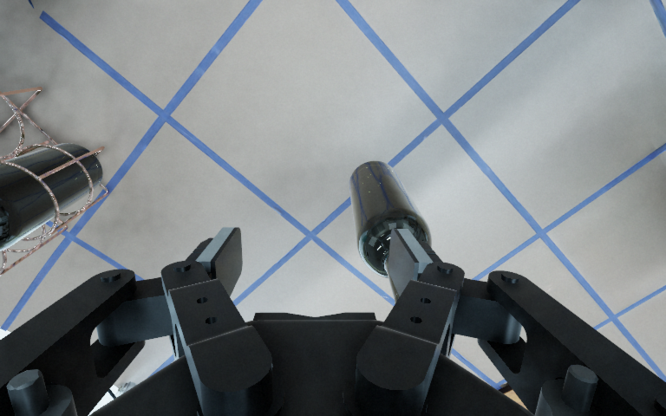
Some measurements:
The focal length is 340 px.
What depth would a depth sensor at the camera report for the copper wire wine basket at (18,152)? 0.374 m
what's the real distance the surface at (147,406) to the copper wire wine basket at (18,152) 0.454 m
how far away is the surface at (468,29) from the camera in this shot 0.385 m
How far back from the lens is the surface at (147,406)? 0.059 m
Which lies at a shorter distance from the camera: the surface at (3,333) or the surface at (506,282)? the surface at (506,282)
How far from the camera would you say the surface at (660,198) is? 0.485 m
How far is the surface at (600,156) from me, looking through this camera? 0.455 m
